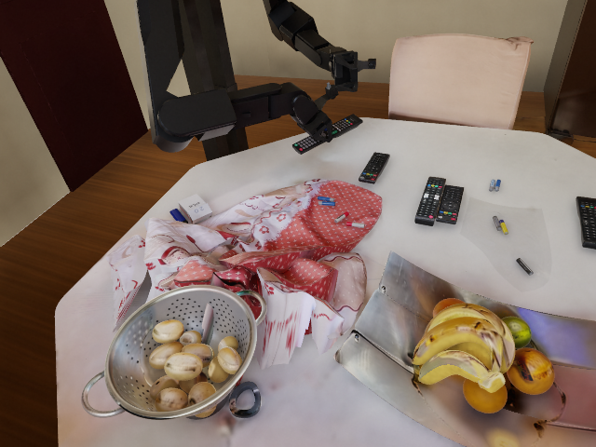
**How far away from the viewer does the orange near (530, 375) sit? Use a full sentence.**
The distance between the lens and the orange near (530, 375) is 65.6 centimeters.

**Distance of the orange near (530, 375) relative to the long black remote near (349, 123)? Use a full sentence.**
Taking depth into account, the long black remote near (349, 123) and the orange near (530, 375) are 82.4 centimeters apart.

**From where this photo was taken, how far away is the clear plastic bag near (496, 228)? Use a full sentence.**
The distance between the camera and the clear plastic bag near (496, 228) comes out to 99.4 centimeters.

**What depth does the camera see the yellow bananas near (452, 331) at? Use a full sentence.**
The depth at the yellow bananas near (452, 331) is 67.5 centimeters.

**Looking at this photo, what's the depth of the potato near (175, 367)? Use a full sentence.**
Judging by eye, the potato near (175, 367) is 67.7 centimeters from the camera.

**Camera-wise, the surface at (174, 397) or the surface at (184, 24), which is closer? Use a full sentence.**
Looking at the surface at (174, 397) and the surface at (184, 24), the camera sits closer to the surface at (174, 397).

